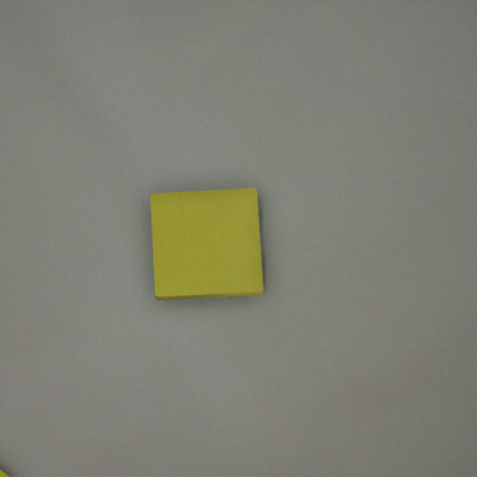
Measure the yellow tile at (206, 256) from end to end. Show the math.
Physical size ≈ 2.6 cm
Opposite edges: (203, 190), (209, 298)
Size in the image = √((209 - 203)² + (298 - 190)²) = 108 px
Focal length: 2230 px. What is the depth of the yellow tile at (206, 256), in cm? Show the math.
Depth = focal length × physical size / size in the image = 2230 × 2.6 / 108 = 53.7 cm
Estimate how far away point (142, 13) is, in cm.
54.5
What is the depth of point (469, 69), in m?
0.539
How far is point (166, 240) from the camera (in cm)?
52.5
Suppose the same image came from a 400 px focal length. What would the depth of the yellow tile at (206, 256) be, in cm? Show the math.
Depth = focal length × physical size / size in the image = 400 × 2.6 / 108 = 9.6 cm
